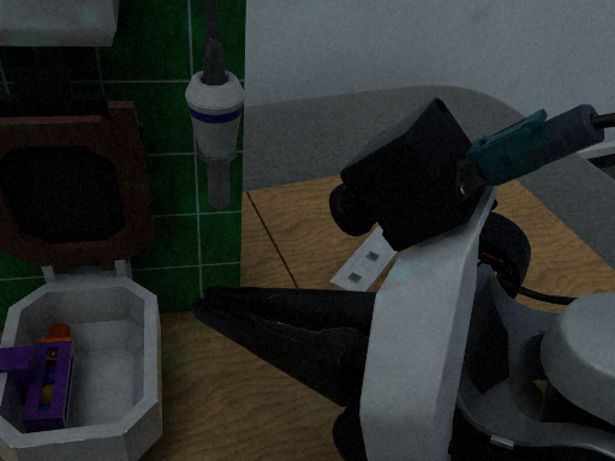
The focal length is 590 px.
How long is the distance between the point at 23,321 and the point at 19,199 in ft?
0.206

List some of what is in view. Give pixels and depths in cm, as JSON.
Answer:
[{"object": "plug", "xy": [65, 331], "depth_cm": 29.8}, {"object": "cage", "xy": [23, 376], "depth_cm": 26.2}, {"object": "white tapered cylinder", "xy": [219, 130], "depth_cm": 21.9}, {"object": "rod", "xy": [214, 73], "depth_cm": 20.9}]

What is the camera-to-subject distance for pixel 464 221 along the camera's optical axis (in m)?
0.155

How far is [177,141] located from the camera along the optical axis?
28.4cm

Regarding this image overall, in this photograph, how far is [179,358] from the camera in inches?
13.36

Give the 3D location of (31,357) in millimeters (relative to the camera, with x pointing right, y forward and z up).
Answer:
(-125, 268, -58)

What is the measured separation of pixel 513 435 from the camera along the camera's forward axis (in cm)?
17.2

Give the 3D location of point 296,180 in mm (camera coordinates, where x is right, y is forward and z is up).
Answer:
(-10, 510, 43)

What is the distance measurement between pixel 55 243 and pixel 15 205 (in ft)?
0.094

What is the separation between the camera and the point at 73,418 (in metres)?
0.287

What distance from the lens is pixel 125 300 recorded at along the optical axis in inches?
12.19

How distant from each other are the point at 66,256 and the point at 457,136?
0.672 feet

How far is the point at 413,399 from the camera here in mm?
148

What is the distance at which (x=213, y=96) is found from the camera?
209 millimetres

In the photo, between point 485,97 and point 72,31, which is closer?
point 72,31

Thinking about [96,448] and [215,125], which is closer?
[215,125]

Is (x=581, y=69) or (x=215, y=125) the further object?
(x=581, y=69)

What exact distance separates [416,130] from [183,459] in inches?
8.61
